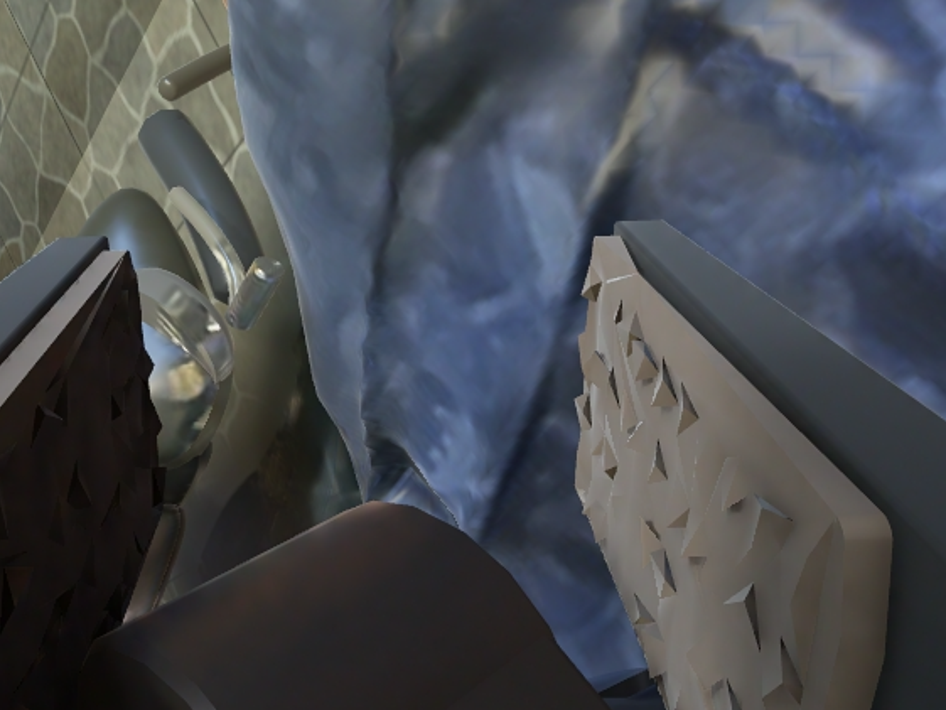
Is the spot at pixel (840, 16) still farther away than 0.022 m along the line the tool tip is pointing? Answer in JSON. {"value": true}
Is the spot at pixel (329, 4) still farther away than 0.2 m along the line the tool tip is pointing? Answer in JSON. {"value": false}
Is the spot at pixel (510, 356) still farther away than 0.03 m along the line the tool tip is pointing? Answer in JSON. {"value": true}
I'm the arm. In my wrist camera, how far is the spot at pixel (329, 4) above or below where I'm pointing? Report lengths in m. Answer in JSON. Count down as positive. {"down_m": -0.027}
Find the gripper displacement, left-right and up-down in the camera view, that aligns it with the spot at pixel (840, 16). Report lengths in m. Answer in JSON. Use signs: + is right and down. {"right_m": 0.059, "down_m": -0.027}
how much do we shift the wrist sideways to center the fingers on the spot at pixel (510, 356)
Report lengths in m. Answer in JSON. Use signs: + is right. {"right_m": 0.023}
